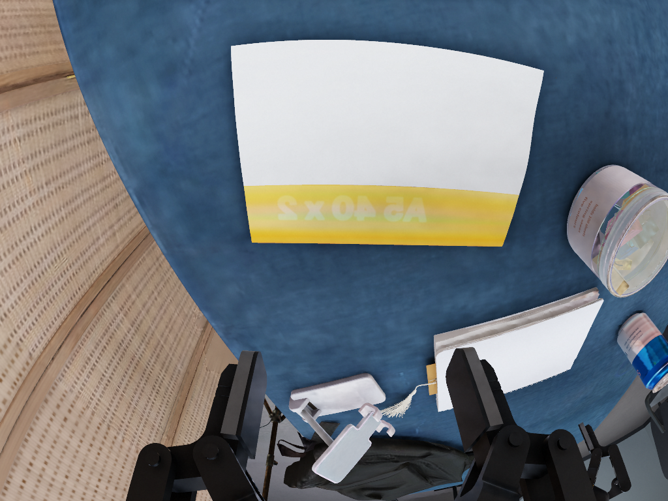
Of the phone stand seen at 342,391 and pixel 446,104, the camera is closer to pixel 446,104.
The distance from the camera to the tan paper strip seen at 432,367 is 31.9 centimeters.
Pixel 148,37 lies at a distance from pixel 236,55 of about 7.8 centimeters.
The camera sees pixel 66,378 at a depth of 45.3 centimeters.
